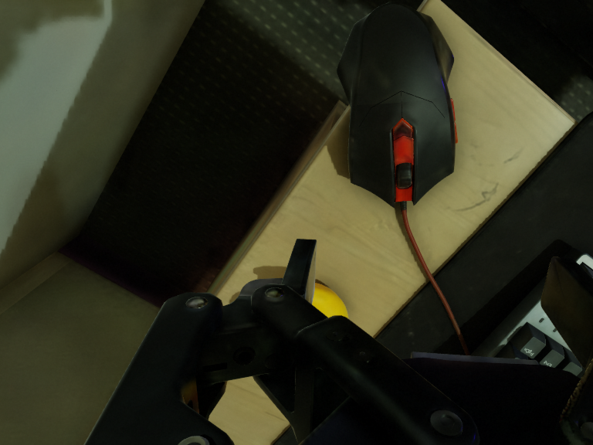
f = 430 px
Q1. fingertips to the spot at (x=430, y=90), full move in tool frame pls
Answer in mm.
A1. Right by 12 mm; up by 56 mm; forward by 94 mm.

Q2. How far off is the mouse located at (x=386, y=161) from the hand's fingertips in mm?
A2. About 101 mm.

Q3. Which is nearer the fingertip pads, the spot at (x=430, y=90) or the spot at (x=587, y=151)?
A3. The spot at (x=430, y=90).

